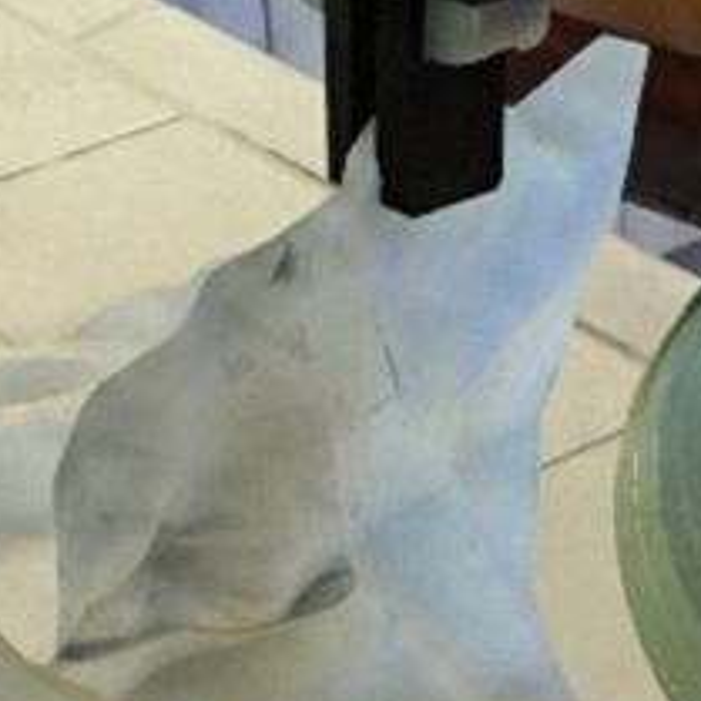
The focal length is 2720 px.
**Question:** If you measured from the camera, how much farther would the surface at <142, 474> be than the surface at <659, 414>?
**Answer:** ~220 millimeters.

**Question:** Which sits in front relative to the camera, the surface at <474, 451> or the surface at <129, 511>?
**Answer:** The surface at <129, 511>.

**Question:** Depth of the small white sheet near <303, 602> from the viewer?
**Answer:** ~453 millimeters.

